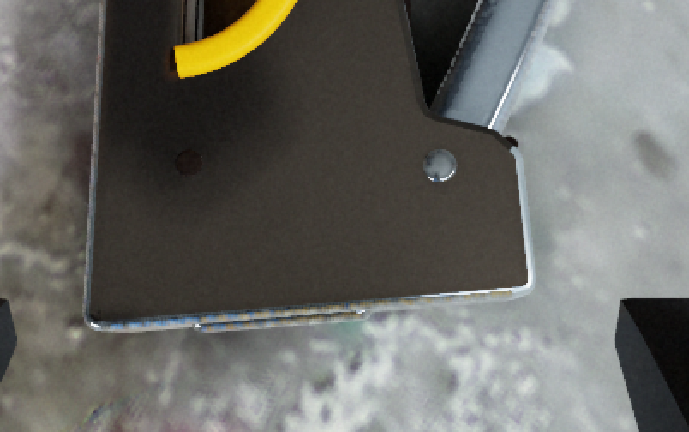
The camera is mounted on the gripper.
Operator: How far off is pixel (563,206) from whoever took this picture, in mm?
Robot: That's 182 mm.
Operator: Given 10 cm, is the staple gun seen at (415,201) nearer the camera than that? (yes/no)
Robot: no
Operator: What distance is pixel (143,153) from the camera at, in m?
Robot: Its depth is about 0.163 m.
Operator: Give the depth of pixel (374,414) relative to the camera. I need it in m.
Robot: Around 0.178 m.
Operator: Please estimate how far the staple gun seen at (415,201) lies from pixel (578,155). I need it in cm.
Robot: ~4.3 cm
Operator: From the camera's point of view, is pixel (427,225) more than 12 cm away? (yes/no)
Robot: yes
